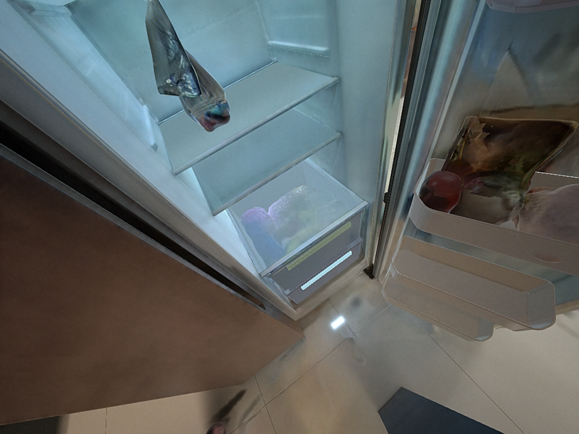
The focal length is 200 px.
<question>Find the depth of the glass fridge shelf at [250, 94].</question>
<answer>~57.8 centimetres</answer>
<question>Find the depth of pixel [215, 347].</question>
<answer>~53.6 centimetres</answer>
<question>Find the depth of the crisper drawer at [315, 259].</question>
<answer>~79.3 centimetres</answer>
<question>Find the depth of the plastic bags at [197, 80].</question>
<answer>~37.7 centimetres</answer>
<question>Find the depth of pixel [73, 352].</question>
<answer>~29.2 centimetres</answer>
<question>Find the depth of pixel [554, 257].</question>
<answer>~31.7 centimetres</answer>
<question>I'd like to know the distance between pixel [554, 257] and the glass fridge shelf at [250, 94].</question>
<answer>~72.4 centimetres</answer>
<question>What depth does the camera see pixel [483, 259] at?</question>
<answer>~60.0 centimetres</answer>
